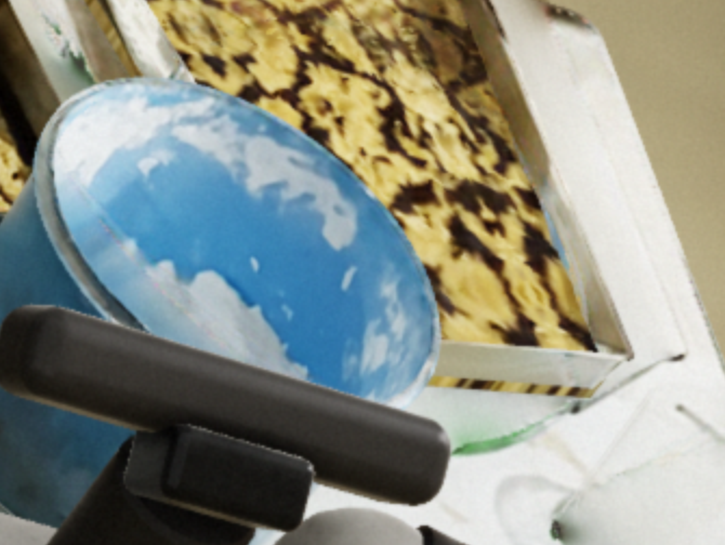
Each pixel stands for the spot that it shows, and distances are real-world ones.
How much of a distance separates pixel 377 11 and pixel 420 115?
0.096 meters

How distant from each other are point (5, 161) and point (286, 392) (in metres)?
1.183

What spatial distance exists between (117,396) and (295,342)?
45.18 inches

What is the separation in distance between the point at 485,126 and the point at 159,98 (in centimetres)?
45.2

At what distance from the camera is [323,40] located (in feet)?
11.056

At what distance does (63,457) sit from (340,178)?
255 mm

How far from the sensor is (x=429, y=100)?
11.116ft

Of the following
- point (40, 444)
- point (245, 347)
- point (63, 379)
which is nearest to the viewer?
point (63, 379)

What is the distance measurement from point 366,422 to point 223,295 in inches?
44.17

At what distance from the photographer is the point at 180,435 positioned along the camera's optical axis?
1918 millimetres

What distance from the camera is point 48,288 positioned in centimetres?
286.4

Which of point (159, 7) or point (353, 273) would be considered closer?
point (353, 273)

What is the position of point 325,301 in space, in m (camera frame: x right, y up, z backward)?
(-0.021, -0.017, -3.045)

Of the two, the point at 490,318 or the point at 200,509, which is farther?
the point at 490,318

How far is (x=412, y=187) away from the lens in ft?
10.866

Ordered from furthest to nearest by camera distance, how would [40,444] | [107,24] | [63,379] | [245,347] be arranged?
[107,24], [245,347], [40,444], [63,379]

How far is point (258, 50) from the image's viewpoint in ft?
10.914

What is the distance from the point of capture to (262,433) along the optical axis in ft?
6.368

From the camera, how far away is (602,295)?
3302mm

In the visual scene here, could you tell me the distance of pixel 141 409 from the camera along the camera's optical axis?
6.298ft

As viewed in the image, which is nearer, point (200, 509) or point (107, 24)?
point (200, 509)

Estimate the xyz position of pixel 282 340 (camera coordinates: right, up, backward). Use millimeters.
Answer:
(-46, -39, -3067)

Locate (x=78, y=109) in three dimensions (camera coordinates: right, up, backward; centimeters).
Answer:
(-15.6, 9.0, -293.3)
